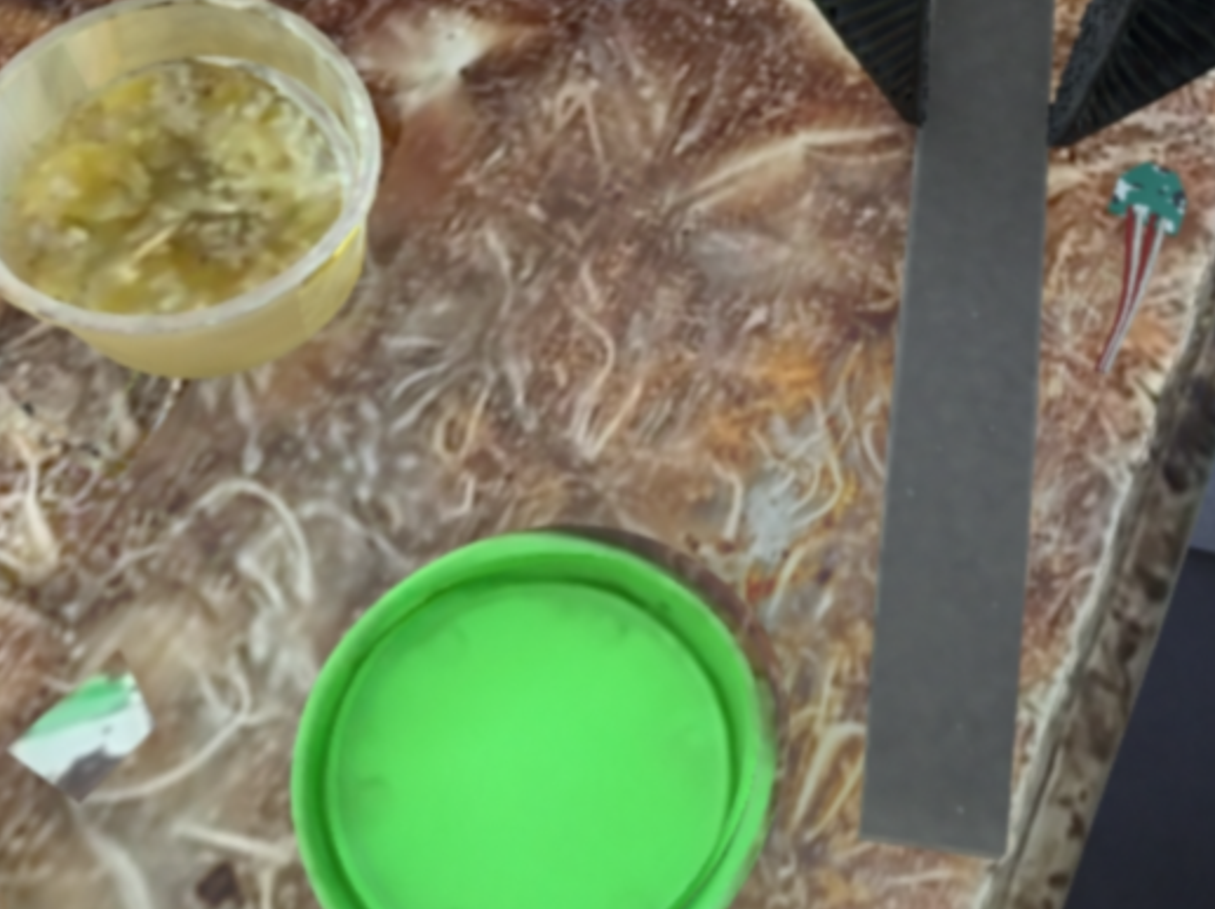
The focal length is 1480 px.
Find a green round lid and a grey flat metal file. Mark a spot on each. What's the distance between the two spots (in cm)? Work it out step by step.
Green round lid: at (536, 870), depth ≈ 23.7 cm
Grey flat metal file: at (950, 393), depth ≈ 25.6 cm
Gap across the image ≈ 10.2 cm
Depth gap = 25.6 − 23.7 = 1.9 cm
Straight-line distance = √(gap across the image² + depth gap²) = √(10.2² + 1.9²) = 10.4 cm
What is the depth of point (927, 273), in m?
0.267
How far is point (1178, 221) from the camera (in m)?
0.308
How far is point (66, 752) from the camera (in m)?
0.242
